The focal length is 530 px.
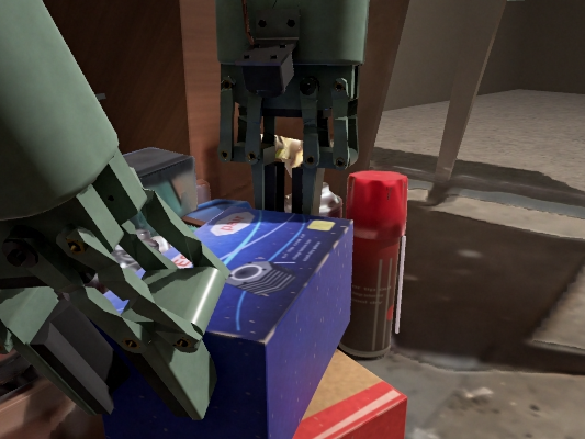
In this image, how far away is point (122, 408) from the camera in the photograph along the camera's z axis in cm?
25.3

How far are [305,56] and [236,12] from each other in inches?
2.02

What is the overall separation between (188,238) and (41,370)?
0.298ft

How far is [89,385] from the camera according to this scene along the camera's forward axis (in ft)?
0.72

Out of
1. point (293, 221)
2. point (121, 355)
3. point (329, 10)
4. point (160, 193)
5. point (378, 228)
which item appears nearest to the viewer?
point (121, 355)

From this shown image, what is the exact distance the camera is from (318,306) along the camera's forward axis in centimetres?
28.4

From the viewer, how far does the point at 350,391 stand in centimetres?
32.9

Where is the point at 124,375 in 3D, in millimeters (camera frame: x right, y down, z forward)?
(-75, 70, 241)

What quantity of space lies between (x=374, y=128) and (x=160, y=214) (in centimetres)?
64.4

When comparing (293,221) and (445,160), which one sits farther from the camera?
(445,160)

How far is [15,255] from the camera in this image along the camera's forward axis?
15.1cm

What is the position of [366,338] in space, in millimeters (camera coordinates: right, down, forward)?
(85, 138, 619)

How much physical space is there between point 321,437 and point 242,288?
0.333ft

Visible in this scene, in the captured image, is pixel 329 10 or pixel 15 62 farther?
pixel 329 10

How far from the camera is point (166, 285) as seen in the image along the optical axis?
18.4 centimetres

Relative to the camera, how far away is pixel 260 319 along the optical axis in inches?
8.98

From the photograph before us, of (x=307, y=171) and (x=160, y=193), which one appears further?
(x=160, y=193)

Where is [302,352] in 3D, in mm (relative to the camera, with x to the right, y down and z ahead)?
(5, 66, 264)

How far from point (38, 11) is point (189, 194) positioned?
23.42 inches

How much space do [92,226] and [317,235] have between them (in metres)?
0.18

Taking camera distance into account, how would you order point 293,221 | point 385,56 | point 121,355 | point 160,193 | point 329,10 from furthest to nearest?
point 385,56
point 160,193
point 293,221
point 329,10
point 121,355

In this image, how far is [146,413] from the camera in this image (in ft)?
0.82

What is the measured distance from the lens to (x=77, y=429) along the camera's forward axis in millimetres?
368
